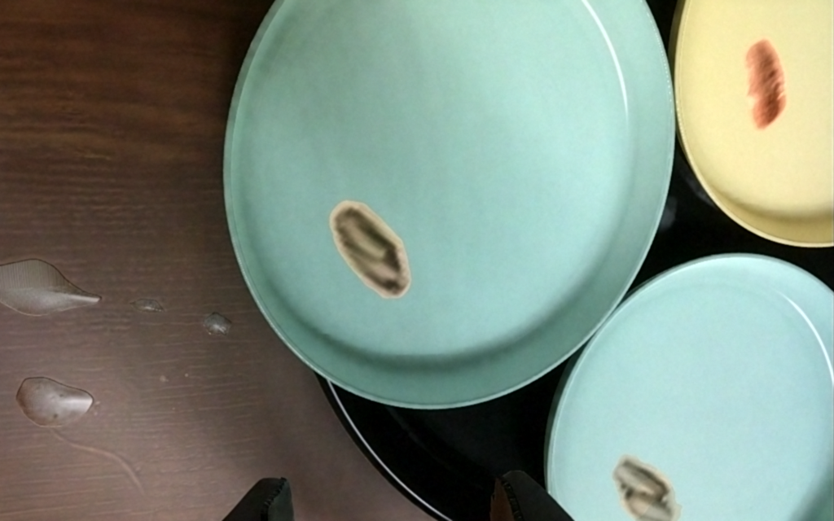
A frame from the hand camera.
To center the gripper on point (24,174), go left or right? left
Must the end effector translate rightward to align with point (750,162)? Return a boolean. True
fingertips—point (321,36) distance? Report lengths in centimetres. 16.6
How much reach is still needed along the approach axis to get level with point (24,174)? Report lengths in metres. 0.150
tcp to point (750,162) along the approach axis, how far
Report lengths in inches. 8.6
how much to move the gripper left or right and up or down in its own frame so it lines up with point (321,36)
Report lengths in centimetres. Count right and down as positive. -2.3, -5.4
